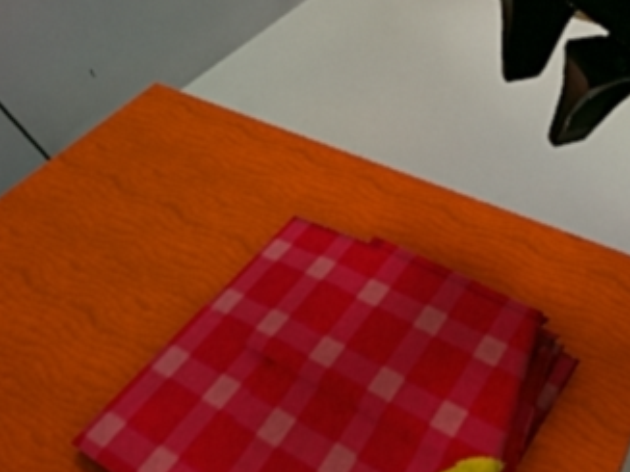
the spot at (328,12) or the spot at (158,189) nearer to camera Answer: The spot at (158,189).
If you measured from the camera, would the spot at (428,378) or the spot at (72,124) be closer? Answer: The spot at (428,378).
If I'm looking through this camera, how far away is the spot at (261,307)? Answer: 427 millimeters.
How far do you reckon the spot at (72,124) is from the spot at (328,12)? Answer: 281 millimeters.
